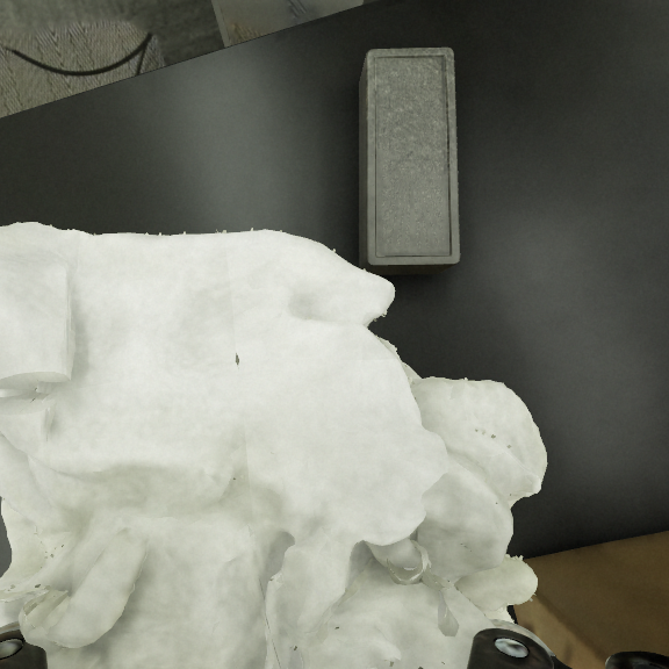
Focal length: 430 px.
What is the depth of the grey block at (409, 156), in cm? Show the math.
Real size ≈ 12.8 cm
Edge pixels: (409, 47), (409, 273)
Size in the image = 273 - 47 = 226 px
Distance = focal length × real size / size in the image = 430 × 12.8 / 226 = 24.4 cm
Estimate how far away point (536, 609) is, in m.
0.21
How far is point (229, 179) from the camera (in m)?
0.27
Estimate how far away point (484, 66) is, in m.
0.27
